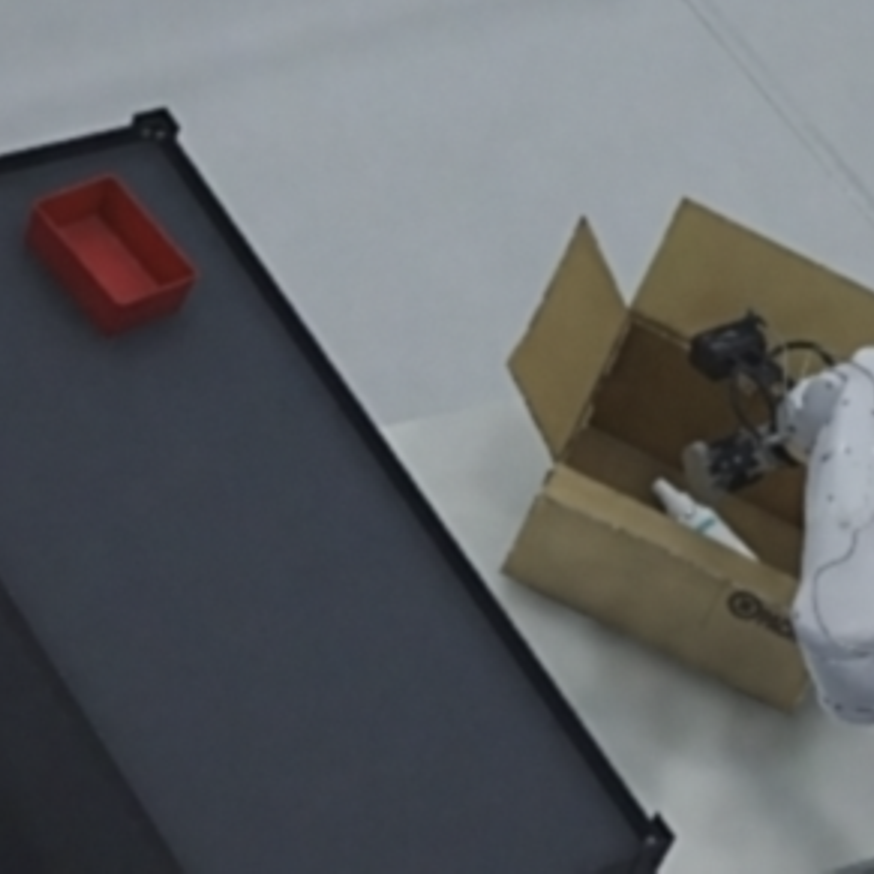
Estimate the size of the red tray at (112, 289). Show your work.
Physical size: about 13.7 cm
Edges: (55, 192), (162, 317)
Size in pixels = sqrt((162 - 55)^2 + (317 - 192)^2) = 165 px
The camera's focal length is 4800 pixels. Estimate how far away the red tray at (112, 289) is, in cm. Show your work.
Distance = focal length * physical size / size in pixels = 4800 * 13.7 / 165 = 398.5 cm
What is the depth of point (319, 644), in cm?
377.4
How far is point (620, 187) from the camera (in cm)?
586.6
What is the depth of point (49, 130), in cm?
560.9
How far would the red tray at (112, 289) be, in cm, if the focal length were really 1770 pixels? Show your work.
Distance = focal length * physical size / size in pixels = 1770 * 13.7 / 165 = 147.0 cm
